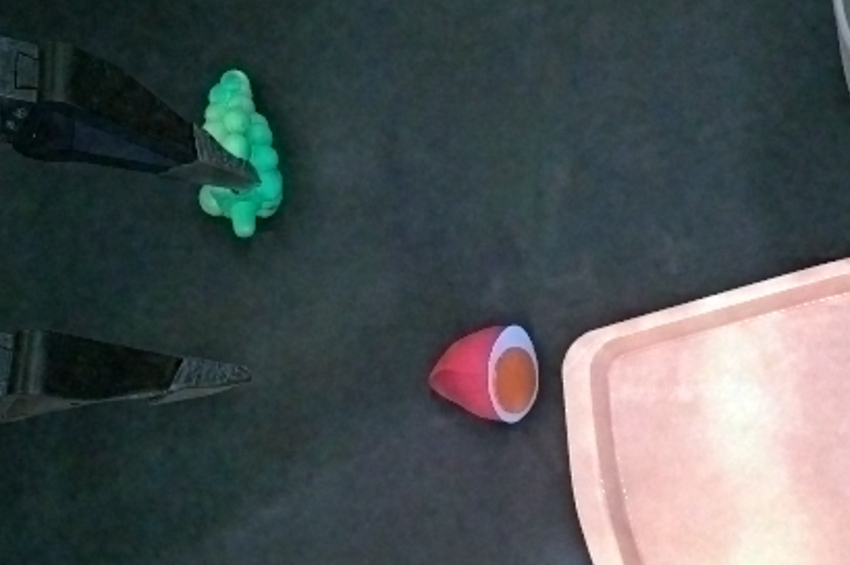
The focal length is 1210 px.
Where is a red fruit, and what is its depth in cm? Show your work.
Pixel: (464, 374)
Edges: (432, 373), (537, 373)
Size in pixels = 537 - 432 = 105 px
True size ≈ 4.7 cm
Distance = focal length × true size / size in pixels = 1210 × 4.7 / 105 = 54.2 cm
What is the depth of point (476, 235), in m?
0.564
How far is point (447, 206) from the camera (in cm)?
57.1
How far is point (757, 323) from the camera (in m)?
0.526
